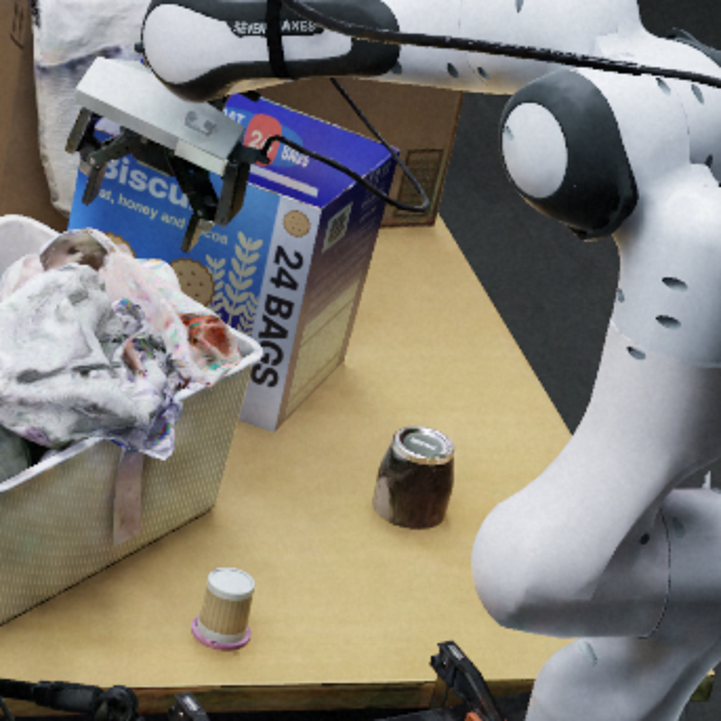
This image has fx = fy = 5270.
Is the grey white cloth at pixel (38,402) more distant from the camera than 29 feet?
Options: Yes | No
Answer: No
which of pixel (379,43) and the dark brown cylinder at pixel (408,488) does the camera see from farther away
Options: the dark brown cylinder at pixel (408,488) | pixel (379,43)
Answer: the dark brown cylinder at pixel (408,488)
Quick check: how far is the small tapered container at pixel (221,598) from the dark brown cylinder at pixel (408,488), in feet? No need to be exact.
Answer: 1 foot
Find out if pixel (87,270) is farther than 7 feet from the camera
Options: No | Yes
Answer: Yes
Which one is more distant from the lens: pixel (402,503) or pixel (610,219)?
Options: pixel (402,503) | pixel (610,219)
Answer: pixel (402,503)
